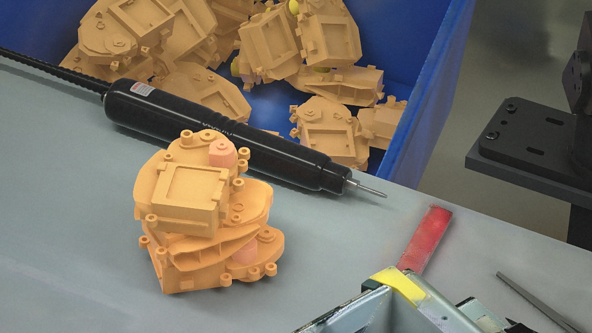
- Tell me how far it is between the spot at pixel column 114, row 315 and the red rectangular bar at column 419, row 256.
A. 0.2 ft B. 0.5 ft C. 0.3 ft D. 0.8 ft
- D
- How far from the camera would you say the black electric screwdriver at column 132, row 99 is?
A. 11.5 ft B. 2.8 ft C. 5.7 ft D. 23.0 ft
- C
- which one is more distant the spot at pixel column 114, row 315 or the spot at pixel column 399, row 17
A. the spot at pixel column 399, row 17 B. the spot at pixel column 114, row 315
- A
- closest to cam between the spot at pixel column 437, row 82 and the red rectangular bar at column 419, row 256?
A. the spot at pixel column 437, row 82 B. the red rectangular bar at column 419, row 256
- B
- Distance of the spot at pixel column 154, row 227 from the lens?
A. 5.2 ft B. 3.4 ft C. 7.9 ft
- A
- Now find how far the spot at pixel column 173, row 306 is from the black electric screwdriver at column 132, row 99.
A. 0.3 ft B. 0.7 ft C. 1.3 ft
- B
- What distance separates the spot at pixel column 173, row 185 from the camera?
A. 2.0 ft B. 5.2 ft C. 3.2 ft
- B
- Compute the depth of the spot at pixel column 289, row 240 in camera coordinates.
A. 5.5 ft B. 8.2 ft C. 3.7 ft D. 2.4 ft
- A
